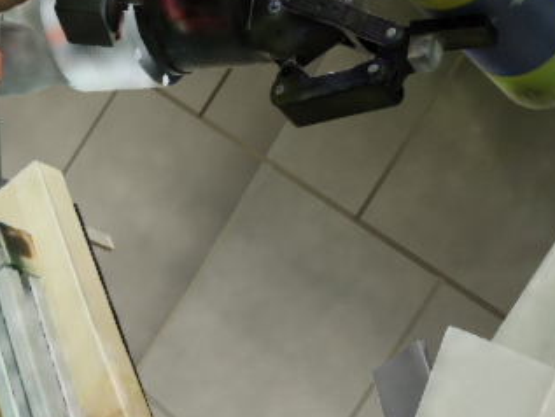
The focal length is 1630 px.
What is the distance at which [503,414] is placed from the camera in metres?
0.357

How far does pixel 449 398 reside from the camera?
36.5 centimetres

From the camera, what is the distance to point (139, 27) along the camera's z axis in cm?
80.2

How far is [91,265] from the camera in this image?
46.05 inches

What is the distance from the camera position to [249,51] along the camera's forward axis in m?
0.798

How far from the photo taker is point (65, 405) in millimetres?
1095

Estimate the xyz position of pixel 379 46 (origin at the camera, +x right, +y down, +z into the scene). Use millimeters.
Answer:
(49, -78, 787)

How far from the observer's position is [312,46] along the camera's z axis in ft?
2.585

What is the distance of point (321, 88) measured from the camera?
76.4 cm

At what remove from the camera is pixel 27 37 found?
32.61 inches
